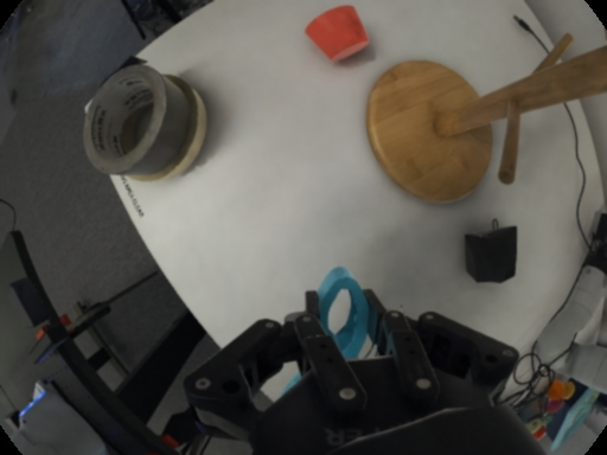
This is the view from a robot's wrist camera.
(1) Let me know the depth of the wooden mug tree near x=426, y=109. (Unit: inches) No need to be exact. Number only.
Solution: 9
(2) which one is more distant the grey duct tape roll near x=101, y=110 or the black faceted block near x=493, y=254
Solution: black faceted block
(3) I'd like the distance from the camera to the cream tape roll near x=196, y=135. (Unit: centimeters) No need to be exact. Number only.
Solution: 21
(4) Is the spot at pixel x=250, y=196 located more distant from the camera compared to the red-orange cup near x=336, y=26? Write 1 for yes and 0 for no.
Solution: 1
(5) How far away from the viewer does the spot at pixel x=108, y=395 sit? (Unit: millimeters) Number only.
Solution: 214
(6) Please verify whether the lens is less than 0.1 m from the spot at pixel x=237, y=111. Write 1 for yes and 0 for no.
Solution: 0
